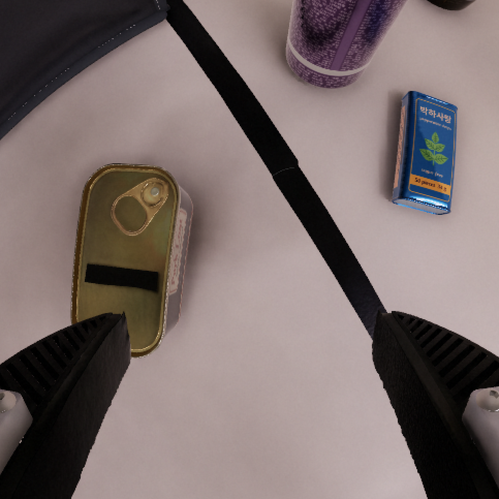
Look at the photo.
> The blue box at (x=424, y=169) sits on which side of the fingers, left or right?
My answer: right.
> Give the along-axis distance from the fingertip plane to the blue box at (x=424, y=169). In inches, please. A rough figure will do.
4 inches from the fingertips.
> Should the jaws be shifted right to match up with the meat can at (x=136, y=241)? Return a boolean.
false
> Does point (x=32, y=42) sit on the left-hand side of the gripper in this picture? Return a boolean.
true
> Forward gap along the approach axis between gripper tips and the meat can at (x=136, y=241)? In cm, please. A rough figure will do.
5 centimetres along the approach axis.
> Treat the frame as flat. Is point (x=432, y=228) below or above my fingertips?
In the frame, point (x=432, y=228) is above the fingertips.
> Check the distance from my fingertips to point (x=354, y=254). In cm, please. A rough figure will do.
Point (x=354, y=254) is 12 centimetres away.
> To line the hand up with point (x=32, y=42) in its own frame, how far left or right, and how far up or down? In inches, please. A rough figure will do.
Move 6 inches left and 6 inches up.
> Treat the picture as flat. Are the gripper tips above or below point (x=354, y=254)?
The gripper tips appear below point (x=354, y=254) in the picture.
